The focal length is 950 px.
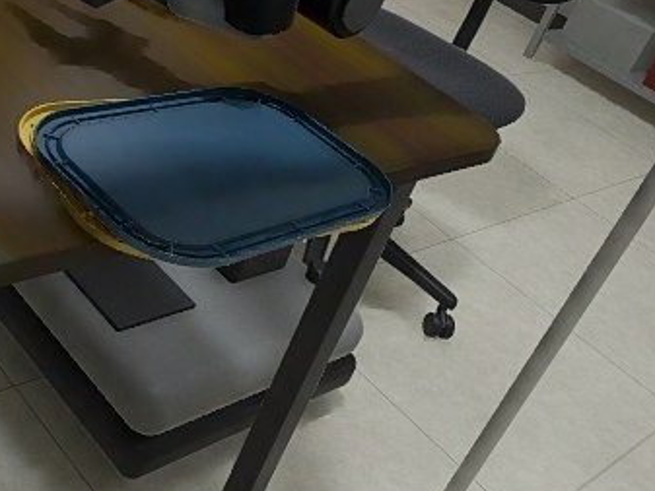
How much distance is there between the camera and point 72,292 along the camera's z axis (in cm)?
133.4

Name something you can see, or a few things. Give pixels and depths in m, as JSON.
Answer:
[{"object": "blue lid", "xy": [240, 196], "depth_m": 0.616}]

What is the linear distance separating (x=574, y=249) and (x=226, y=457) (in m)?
1.314

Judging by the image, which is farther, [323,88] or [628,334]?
[628,334]

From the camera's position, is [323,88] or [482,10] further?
[482,10]

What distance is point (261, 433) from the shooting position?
3.604ft

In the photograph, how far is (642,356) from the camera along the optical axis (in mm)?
2180

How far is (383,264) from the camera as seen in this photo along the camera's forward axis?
6.887 ft

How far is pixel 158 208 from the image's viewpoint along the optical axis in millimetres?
571

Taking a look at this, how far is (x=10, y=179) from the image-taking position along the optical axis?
564 mm

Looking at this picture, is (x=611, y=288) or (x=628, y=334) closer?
(x=628, y=334)

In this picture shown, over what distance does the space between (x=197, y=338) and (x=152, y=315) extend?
72 mm

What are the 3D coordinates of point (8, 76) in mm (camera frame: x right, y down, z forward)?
(-233, -124, 666)

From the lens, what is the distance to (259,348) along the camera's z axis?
1389mm

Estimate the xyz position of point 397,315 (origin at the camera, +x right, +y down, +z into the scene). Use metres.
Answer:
(0.136, 0.140, 1.960)

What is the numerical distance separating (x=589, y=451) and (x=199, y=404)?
85.6cm

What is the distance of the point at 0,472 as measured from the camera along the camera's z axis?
1.283m

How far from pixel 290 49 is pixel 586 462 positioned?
3.864 ft
